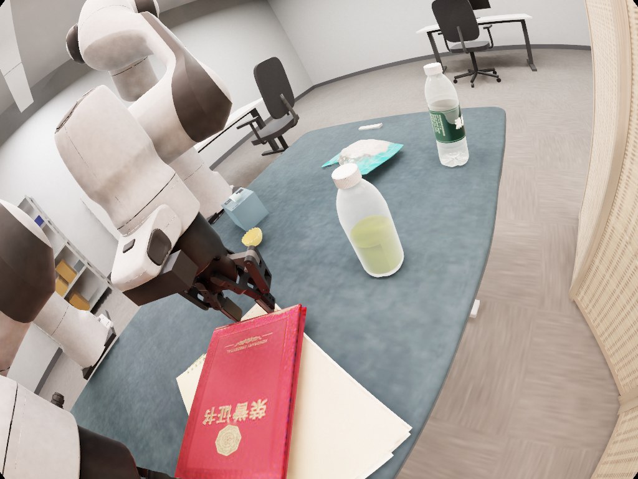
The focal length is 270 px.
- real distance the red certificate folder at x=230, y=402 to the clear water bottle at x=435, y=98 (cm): 52
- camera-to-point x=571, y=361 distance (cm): 60
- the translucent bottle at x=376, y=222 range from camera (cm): 30
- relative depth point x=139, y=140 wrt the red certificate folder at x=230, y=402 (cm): -6
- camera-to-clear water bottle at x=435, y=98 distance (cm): 38
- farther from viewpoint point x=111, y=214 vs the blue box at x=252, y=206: blue box at x=252, y=206
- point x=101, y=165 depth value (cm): 18
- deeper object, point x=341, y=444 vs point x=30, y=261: point x=341, y=444
